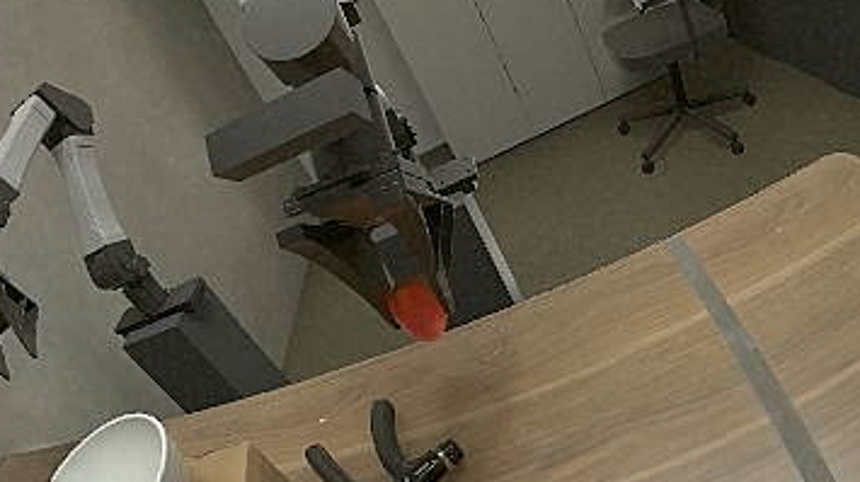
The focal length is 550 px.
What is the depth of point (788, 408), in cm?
27.6
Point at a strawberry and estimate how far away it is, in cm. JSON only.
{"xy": [420, 311], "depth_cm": 36.3}
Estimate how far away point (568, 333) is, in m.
0.44
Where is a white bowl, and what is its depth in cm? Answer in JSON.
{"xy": [102, 463], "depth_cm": 35.6}
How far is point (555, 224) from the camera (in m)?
2.04
